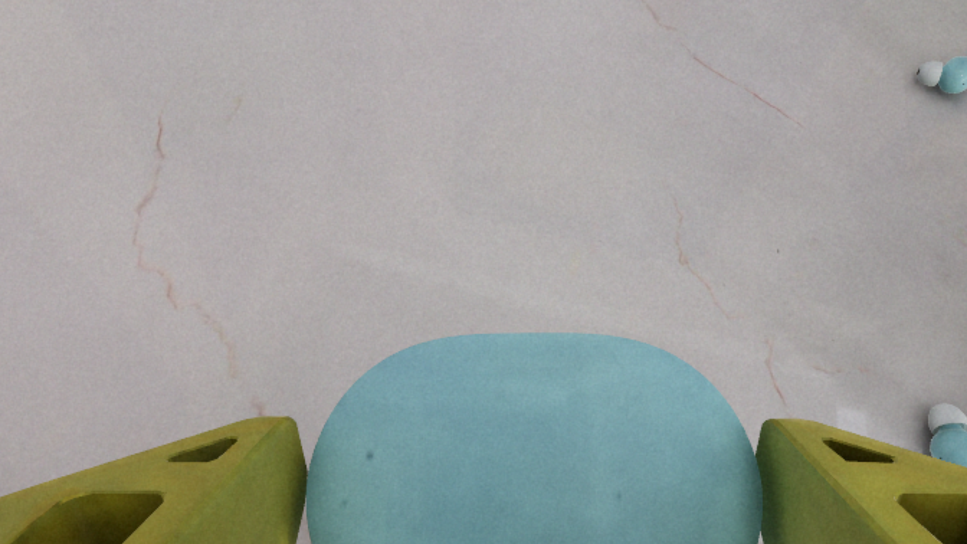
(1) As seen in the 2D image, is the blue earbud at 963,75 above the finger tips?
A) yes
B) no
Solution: A
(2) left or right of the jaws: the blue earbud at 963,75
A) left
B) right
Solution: B
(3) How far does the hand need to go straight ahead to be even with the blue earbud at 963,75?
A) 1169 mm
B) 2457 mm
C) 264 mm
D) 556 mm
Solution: C
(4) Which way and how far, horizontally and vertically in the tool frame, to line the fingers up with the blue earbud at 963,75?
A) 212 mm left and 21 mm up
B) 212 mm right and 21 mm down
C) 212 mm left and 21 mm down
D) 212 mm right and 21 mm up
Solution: B
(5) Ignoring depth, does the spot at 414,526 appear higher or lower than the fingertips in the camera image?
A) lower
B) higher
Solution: A
